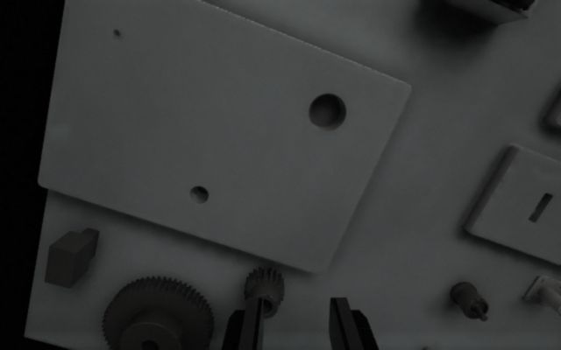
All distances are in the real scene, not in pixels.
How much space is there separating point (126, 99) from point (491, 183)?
0.18 meters

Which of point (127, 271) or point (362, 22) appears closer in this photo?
point (362, 22)

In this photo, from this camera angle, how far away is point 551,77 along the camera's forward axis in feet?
0.51

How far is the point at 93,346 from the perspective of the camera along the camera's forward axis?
0.20 m

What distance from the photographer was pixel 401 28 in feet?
0.48

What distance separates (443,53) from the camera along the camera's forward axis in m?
0.15

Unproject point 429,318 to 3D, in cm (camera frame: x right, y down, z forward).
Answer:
(9.1, 8.8, 19.6)

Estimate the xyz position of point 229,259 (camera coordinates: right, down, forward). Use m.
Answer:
(-0.029, 0.048, 0.184)

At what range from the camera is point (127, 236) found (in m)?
0.18

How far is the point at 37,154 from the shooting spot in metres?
0.17

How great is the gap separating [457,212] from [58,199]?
21.5cm

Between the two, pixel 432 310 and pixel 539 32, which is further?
pixel 432 310

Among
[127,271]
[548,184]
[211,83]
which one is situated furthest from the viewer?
[127,271]

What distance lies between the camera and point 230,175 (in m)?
0.15

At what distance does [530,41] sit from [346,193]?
110 millimetres

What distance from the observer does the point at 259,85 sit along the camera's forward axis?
142 mm
